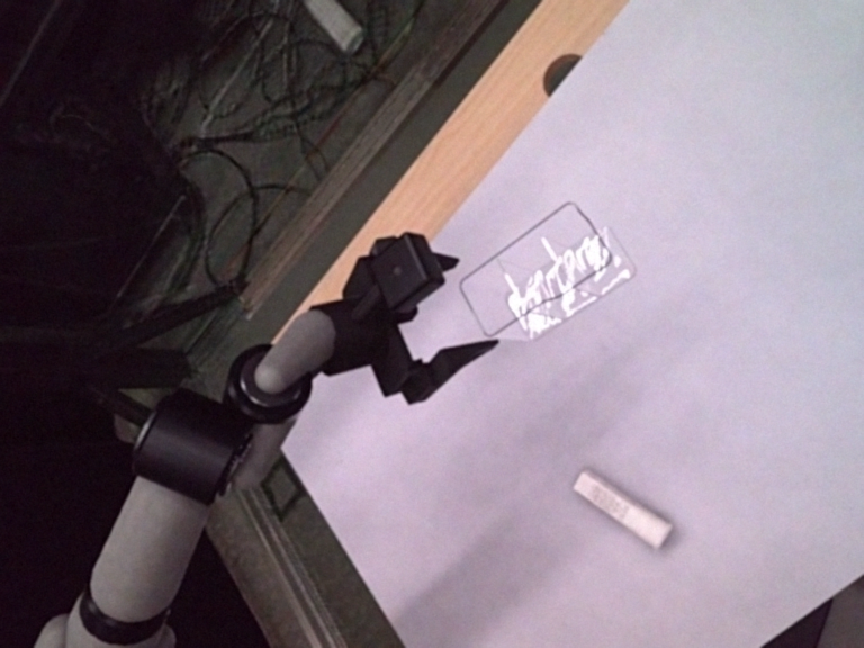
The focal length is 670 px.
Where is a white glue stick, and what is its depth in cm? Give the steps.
Location: (606, 501)
Endpoints: (579, 477), (635, 517)
Apparent size = sqrt((635 - 579)^2 + (517 - 477)^2) = 69 px
Real size: about 6.0 cm
Depth = focal length * real size / apparent size = 670 * 6.0 / 69 = 58.3 cm
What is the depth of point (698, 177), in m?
0.607
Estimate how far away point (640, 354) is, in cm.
62.3
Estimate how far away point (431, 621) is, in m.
0.713
